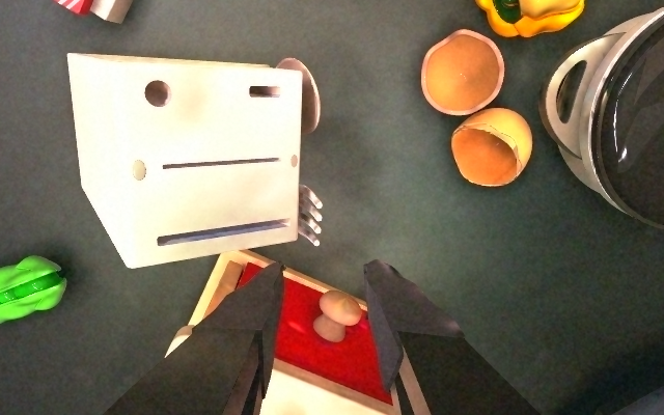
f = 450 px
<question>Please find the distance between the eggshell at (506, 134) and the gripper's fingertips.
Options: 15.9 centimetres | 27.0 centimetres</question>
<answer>15.9 centimetres</answer>
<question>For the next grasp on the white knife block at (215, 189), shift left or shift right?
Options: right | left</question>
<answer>left</answer>
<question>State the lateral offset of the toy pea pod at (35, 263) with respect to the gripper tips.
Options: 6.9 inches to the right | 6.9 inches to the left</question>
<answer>6.9 inches to the left</answer>
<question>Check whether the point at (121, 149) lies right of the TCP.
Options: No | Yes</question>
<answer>No</answer>
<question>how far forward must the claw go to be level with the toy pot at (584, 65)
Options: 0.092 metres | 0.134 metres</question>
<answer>0.134 metres</answer>
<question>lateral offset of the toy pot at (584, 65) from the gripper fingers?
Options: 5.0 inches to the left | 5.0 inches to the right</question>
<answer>5.0 inches to the right</answer>
